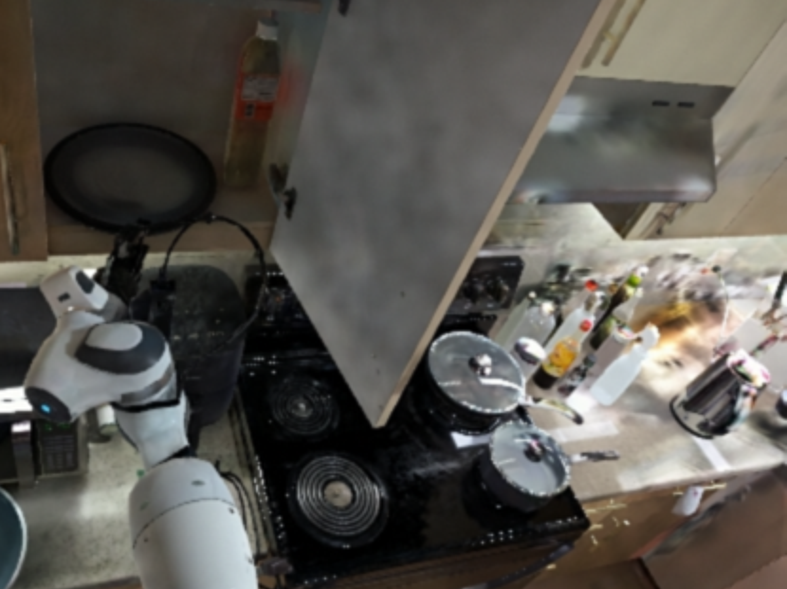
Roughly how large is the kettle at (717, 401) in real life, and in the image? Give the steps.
Actual size ≈ 27.4 cm
Edge pixels: (685, 429), (762, 363)
Size in pixels = √((762 − 685)² + (429 − 363)²) = 101 px
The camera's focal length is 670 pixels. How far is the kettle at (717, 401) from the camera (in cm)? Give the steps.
Depth = focal length × actual size ÷ size in pixels = 670 × 27.4 ÷ 101 = 181.8 cm
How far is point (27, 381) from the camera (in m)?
0.822
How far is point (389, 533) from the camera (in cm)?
146.0
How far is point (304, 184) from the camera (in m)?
1.066
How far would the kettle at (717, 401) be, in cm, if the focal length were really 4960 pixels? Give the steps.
Depth = focal length × actual size ÷ size in pixels = 4960 × 27.4 ÷ 101 = 1345.6 cm
